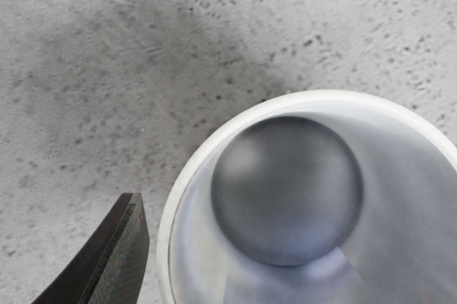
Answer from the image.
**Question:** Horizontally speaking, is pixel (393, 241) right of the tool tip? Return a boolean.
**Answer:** True

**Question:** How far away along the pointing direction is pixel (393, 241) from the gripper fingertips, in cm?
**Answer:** About 1.5 cm.

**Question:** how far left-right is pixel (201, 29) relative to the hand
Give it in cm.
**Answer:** Left: 3.9 cm.

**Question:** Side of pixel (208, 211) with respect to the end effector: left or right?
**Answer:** Left.

